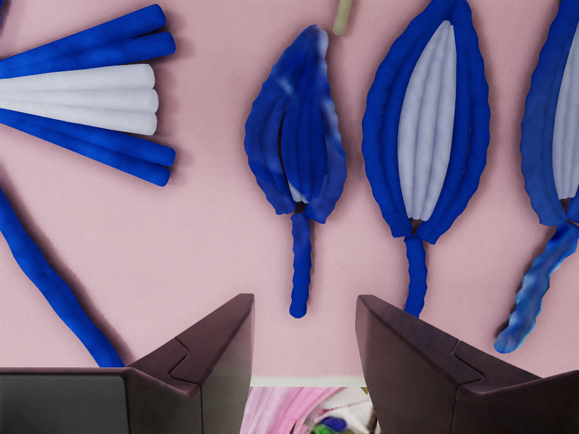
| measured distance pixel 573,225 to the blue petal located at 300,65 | 10.1 centimetres. |
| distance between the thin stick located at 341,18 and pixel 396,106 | 2.9 centimetres. |
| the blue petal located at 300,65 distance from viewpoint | 11.8 centimetres. |
